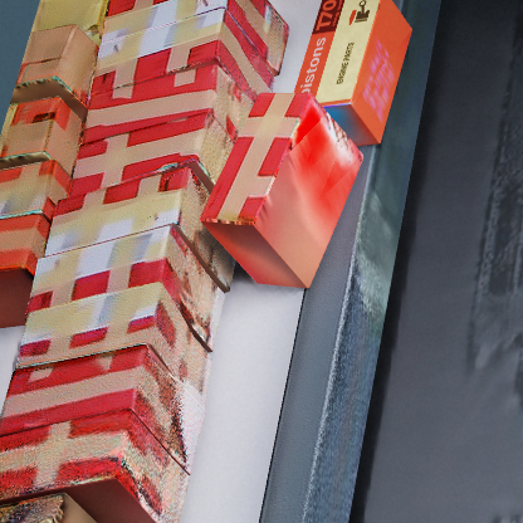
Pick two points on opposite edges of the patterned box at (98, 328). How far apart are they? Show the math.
Actual size ~ 14.4 cm
Edges: (27, 314), (204, 349)
Size in the image = sqrt((204 - 27)**2 + (349 - 314)**2) = 180 px
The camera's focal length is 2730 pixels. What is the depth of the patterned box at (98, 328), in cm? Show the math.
Distance from the camera = focal length * actual size / size in the image = 2730 * 14.4 / 180 = 218.4 cm
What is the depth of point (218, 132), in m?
2.219
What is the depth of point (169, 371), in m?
2.107
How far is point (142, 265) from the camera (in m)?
2.141
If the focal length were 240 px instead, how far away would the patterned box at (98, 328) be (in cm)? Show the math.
Distance from the camera = focal length * actual size / size in the image = 240 * 14.4 / 180 = 19.2 cm
